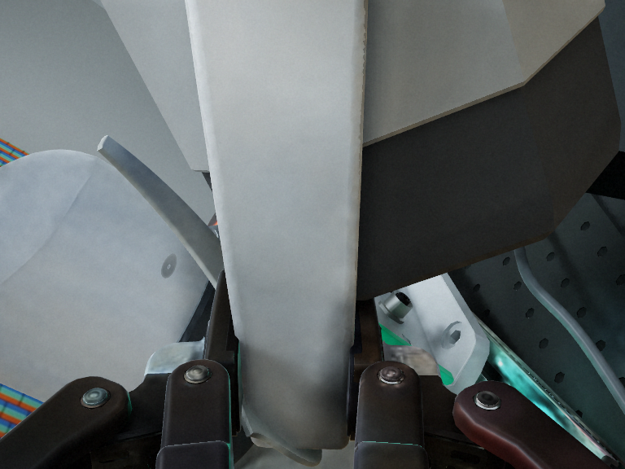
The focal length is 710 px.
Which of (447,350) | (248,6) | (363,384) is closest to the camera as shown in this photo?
(248,6)

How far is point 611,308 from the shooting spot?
34.4 centimetres

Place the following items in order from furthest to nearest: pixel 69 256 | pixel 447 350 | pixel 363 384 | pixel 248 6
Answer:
pixel 447 350 > pixel 69 256 > pixel 363 384 > pixel 248 6

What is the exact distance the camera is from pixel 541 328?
0.38 metres

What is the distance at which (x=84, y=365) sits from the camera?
0.968ft

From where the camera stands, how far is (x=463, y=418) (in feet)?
0.43

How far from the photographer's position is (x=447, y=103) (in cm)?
13.0

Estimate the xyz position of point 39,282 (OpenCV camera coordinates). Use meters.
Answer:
(-0.108, 0.019, 0.281)

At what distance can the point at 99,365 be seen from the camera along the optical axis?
29.6 cm

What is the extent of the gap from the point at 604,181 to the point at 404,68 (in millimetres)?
230

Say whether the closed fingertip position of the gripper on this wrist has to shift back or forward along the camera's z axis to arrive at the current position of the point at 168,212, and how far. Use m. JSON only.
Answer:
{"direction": "forward", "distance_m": 0.030}

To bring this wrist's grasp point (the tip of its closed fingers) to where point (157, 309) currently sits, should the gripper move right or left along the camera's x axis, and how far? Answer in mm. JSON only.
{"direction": "left", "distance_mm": 62}

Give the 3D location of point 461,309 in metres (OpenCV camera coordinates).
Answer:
(0.079, 0.040, 0.379)

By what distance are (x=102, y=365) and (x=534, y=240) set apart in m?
0.20

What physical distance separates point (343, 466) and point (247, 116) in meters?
0.24

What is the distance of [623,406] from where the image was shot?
0.27m

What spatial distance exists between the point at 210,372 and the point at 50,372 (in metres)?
0.18

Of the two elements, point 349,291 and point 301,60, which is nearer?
point 301,60

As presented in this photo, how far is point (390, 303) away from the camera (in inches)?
14.72

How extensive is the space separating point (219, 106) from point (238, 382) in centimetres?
6.0

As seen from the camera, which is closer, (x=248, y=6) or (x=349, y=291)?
(x=248, y=6)

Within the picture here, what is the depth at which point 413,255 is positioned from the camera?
14.8cm

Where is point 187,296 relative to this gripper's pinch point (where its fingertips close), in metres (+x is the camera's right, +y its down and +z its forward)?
(-0.050, 0.010, 0.125)

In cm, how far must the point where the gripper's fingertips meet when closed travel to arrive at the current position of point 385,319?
19.0

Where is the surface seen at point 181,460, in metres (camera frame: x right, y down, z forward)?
(-0.021, 0.036, 0.113)

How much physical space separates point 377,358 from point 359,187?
0.04 m

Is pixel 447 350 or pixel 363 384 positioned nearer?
pixel 363 384
